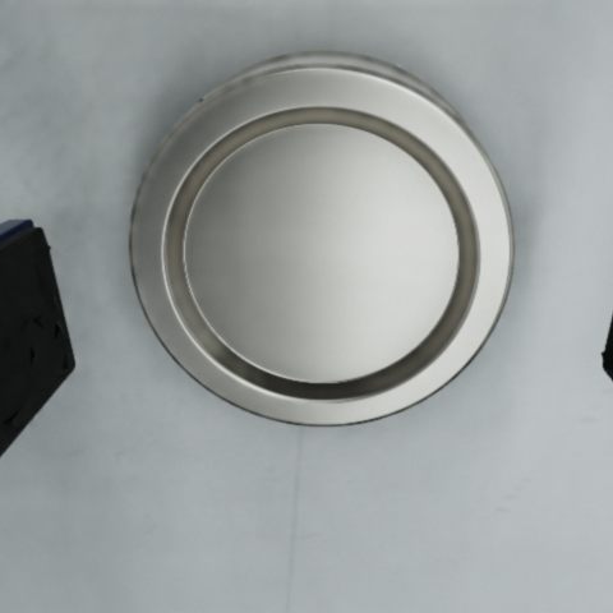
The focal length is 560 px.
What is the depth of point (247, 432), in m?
0.142
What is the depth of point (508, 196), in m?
0.115
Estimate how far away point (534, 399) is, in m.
0.136
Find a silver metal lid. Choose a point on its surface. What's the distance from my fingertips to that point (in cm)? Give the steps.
Where the fingertips would meet: pixel (334, 298), depth ≈ 8.9 cm
Silver metal lid: pixel (332, 289), depth ≈ 10.7 cm
Forward = object depth - fingertip depth = 10.7 - 8.9 = 1.8 cm
Right of the fingertips ≈ 0.0 cm
Down from the fingertips ≈ -0.2 cm
Straight-line distance = sqrt(forward^2 + right^2 + down^2) = sqrt(1.8^2 + 0.0^2 + (-0.2)^2) = 1.8 cm
